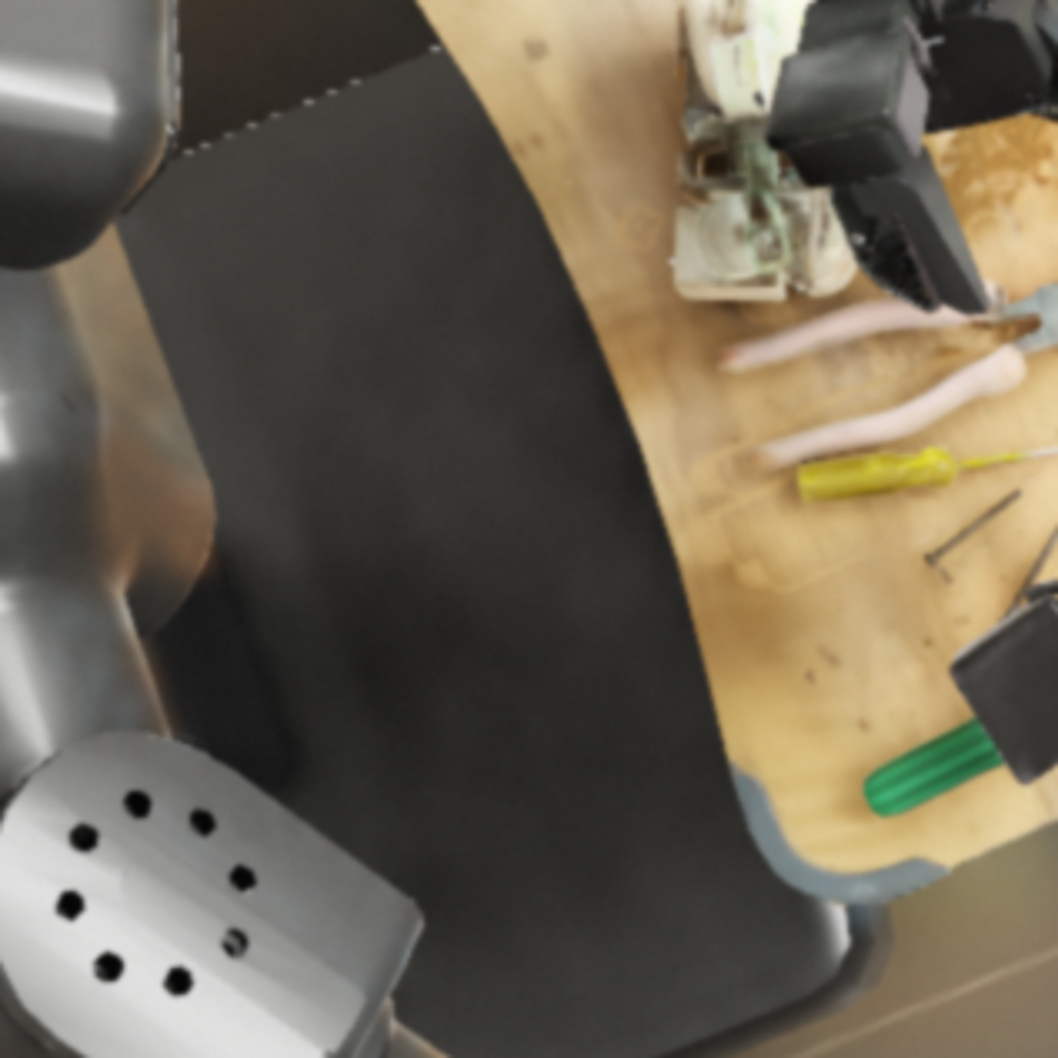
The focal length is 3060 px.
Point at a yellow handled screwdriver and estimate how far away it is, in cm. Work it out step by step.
Pixel: (852, 475)
Opposite edges: (797, 483), (1050, 455)
Span in the image = √((1050 − 797)² + (483 − 455)²) = 255 px
Real span ≈ 11.3 cm
Distance = focal length × real span ÷ span in the image = 3060 × 11.3 ÷ 255 = 135.6 cm
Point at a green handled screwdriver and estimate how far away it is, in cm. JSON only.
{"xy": [912, 772], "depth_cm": 133.4}
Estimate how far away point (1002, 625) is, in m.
1.032
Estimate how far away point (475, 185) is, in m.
1.676
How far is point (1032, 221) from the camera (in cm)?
139.1
